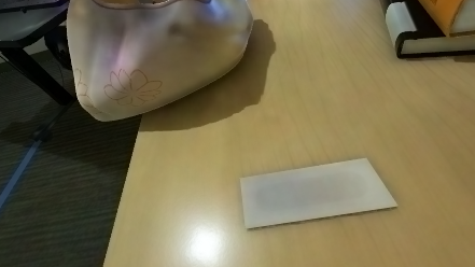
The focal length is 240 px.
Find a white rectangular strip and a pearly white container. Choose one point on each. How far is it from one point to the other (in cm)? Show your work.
White rectangular strip: pixel (339, 193), depth ≈ 16.3 cm
Pearly white container: pixel (180, 32), depth ≈ 19.9 cm
Difference across the image ≈ 16.6 cm
Depth difference = 19.9 − 16.3 = 3.6 cm
Distance = √(difference across the image² + depth difference²) = √(16.6² + 3.6²) = 17.0 cm
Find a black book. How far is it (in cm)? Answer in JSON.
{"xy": [400, 18], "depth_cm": 23.7}
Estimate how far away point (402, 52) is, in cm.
23.3
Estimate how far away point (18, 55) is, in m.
1.271
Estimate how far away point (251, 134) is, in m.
0.217
